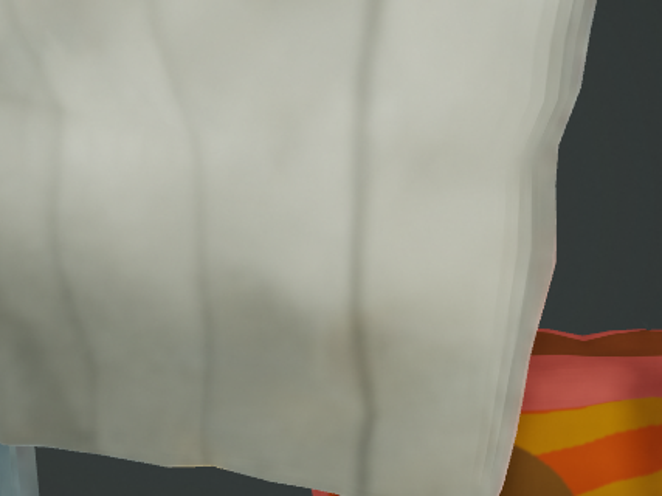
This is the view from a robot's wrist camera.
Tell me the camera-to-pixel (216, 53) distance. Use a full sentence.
From the viewpoint of this photo, pixel (216, 53) is 105 mm away.
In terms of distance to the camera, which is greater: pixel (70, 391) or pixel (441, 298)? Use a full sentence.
Of the two, pixel (70, 391) and pixel (441, 298), the farther is pixel (70, 391).
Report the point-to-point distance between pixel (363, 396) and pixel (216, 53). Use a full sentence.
The straight-line distance between pixel (363, 396) and pixel (216, 53) is 53 mm.
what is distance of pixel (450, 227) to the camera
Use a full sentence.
Looking through the camera, pixel (450, 227) is about 113 mm away.
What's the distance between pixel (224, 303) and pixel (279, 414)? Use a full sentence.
As the crow flies, pixel (224, 303) to pixel (279, 414) is 21 mm.
